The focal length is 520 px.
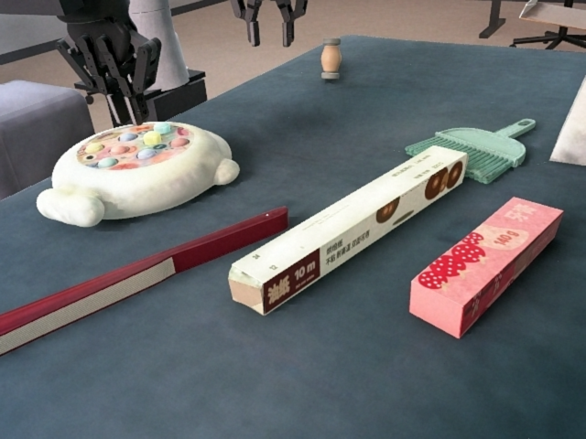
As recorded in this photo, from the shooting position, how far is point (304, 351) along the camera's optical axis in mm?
401

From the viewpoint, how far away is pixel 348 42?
1249 mm

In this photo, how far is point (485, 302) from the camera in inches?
16.52

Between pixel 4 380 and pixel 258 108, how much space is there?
23.68 inches

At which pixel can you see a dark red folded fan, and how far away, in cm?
(127, 282), 46.3 cm

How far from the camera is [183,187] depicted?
59.3cm

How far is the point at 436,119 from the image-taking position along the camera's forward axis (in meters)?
0.794

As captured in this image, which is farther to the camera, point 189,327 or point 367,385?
point 189,327

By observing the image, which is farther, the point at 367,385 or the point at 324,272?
the point at 324,272

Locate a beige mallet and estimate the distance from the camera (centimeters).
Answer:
[327, 61], 96.8 centimeters

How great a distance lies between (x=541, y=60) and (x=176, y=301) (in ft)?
2.953

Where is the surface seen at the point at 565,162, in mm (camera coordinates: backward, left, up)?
(-645, -336, 71)

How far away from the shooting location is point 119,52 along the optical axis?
54.5 cm

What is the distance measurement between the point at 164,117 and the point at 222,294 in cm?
62.2

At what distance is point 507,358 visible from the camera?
383 millimetres

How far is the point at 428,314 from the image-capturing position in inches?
16.38

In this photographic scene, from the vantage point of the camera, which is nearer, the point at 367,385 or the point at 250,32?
the point at 367,385

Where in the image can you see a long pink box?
[476, 271]

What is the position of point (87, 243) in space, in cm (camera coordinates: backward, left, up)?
(-55.2, 21.7, -2.6)

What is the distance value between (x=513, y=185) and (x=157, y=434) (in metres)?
0.468
